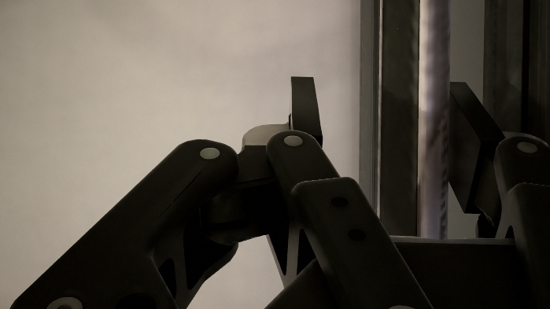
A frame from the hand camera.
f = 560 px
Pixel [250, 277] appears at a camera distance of 36.0 cm.
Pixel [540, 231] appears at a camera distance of 9.2 cm.
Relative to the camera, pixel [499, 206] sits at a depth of 13.1 cm.
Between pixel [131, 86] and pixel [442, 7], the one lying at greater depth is pixel [131, 86].
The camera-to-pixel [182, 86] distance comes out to 36.0 cm.
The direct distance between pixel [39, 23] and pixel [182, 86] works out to 10.0 cm.
